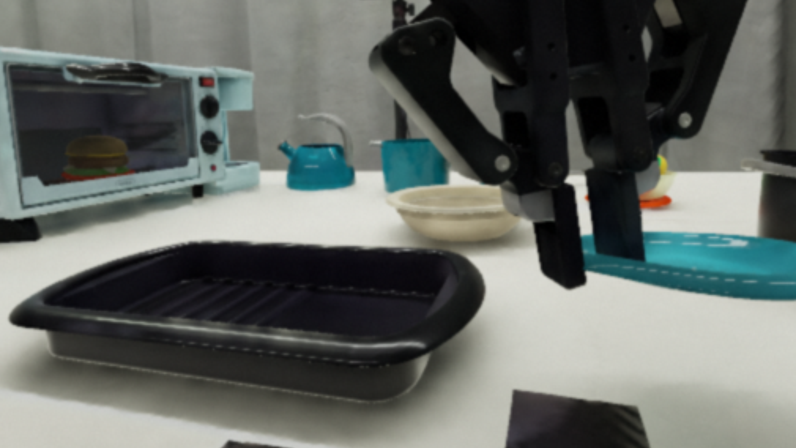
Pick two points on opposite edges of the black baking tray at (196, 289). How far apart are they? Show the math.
Real size ≈ 22.9 cm
Edge pixels: (12, 309), (464, 327)
Apparent size = sqrt((464 - 12)^2 + (327 - 309)^2) = 452 px
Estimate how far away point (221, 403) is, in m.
0.21
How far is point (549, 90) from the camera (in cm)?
15.1
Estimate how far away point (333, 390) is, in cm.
20.9
